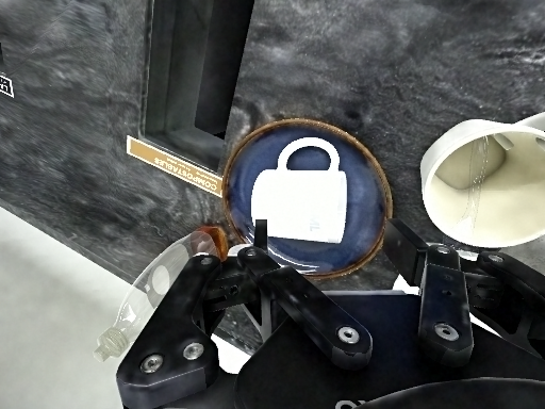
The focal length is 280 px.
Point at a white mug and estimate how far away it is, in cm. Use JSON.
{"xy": [313, 203], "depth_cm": 28.5}
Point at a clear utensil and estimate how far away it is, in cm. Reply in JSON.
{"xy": [463, 233], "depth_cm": 22.4}
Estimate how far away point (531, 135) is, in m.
0.202
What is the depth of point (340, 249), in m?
0.381
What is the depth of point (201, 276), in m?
0.104
